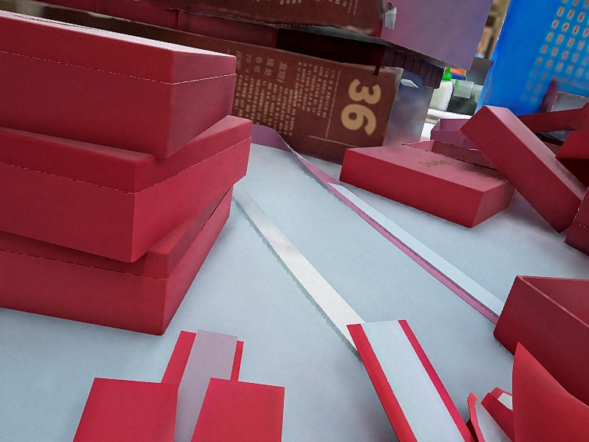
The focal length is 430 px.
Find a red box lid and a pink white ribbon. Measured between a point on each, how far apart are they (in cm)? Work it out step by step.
Red box lid: pixel (399, 170), depth ~ 25.7 cm
Pink white ribbon: pixel (493, 304), depth ~ 15.2 cm
Offset across the image ~ 6.0 cm
Depth offset = 25.7 - 15.2 = 10.5 cm
Distance = sqrt(offset across the image**2 + depth offset**2) = sqrt(6.0**2 + 10.5**2) = 12.1 cm
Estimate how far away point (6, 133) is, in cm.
8.8
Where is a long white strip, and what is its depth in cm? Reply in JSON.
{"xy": [307, 272], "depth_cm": 14.8}
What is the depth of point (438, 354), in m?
0.120
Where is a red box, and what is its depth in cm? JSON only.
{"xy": [54, 92], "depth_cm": 8.8}
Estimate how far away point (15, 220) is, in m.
0.094
